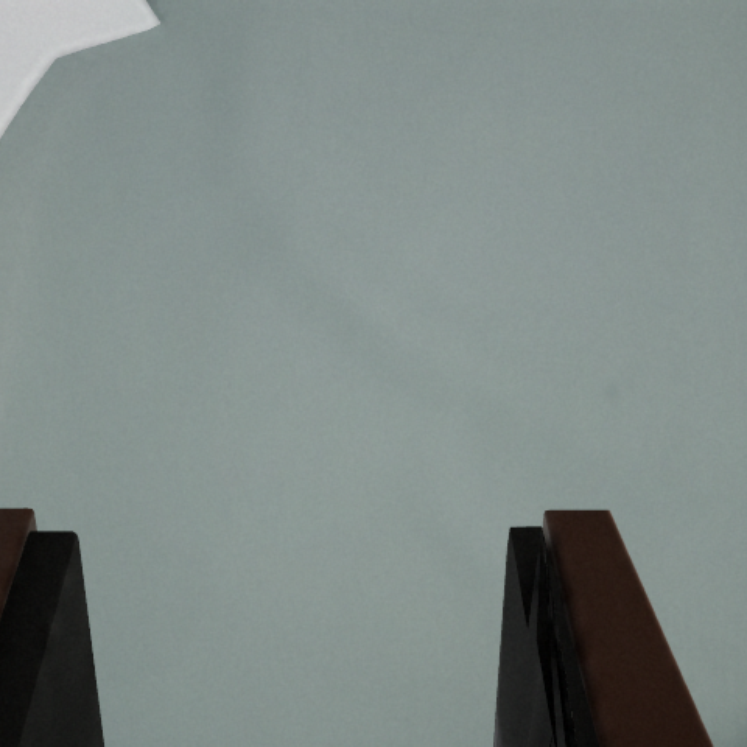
Prompt: aligned with the surface at (x=277, y=53) within 0.019 metres? Return a boolean.
Response: True

Prompt: aligned with the surface at (x=234, y=319) within 0.04 metres? Return a boolean.
Response: False

Prompt: What is the distance between the camera and the surface at (x=234, y=319)? (in metres)
Response: 0.251

